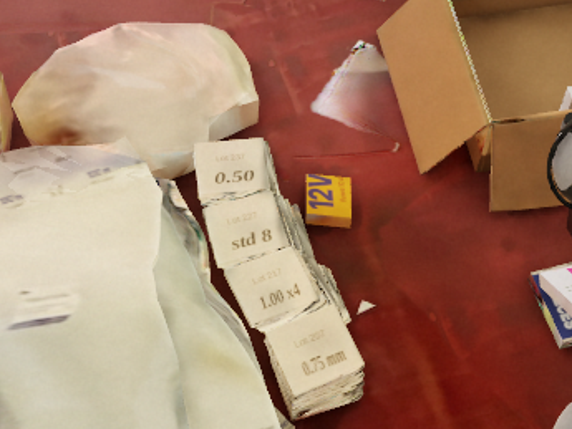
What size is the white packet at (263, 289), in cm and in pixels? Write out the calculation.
True size ≈ 8.9 cm
Edge pixels: (237, 299), (306, 273)
Size in the image = √((306 - 237)² + (299 - 273)²) = 74 px
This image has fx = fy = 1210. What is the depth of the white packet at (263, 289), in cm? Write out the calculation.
Distance = focal length × true size / size in the image = 1210 × 8.9 / 74 = 145.5 cm
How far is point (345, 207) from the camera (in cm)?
157.7
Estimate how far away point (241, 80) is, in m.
1.67
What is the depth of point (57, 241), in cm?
140.1
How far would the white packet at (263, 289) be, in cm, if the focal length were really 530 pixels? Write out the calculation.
Distance = focal length × true size / size in the image = 530 × 8.9 / 74 = 63.7 cm
